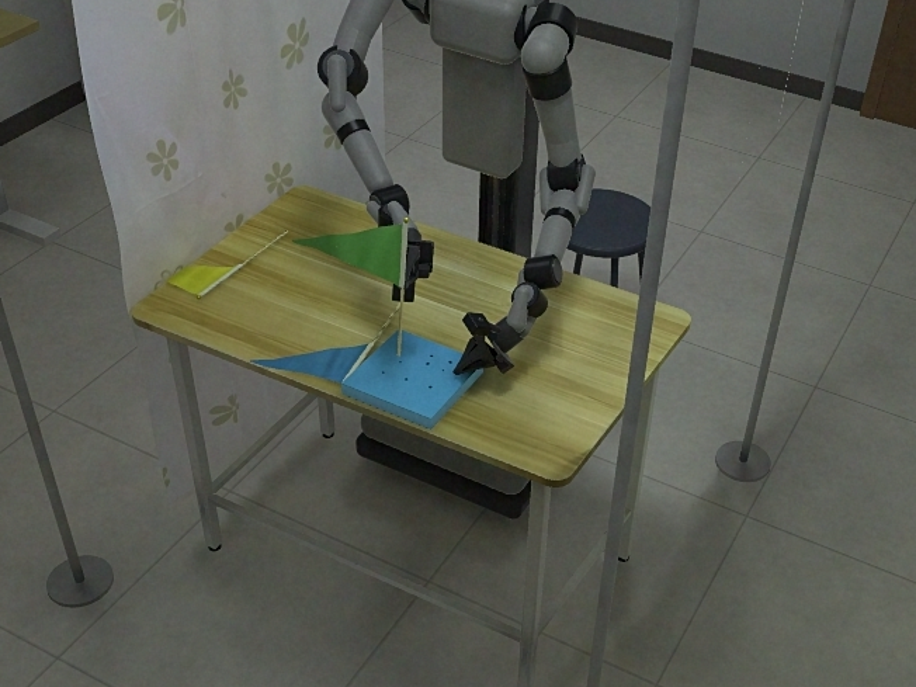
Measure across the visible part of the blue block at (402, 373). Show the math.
Actual span ≈ 20.2 cm
Endpoints: (366, 359), (460, 396)
Apparent span = sqrt((460 - 366)^2 + (396 - 359)^2) = 101 px
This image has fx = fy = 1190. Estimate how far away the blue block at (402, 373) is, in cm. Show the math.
Depth = focal length * actual span / apparent span = 1190 * 20.2 / 101 = 238.0 cm
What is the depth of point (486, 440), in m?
2.18
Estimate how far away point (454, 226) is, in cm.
405.1
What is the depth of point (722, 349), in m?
3.62
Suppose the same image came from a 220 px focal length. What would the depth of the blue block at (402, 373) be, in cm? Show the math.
Depth = focal length * actual span / apparent span = 220 * 20.2 / 101 = 44.0 cm
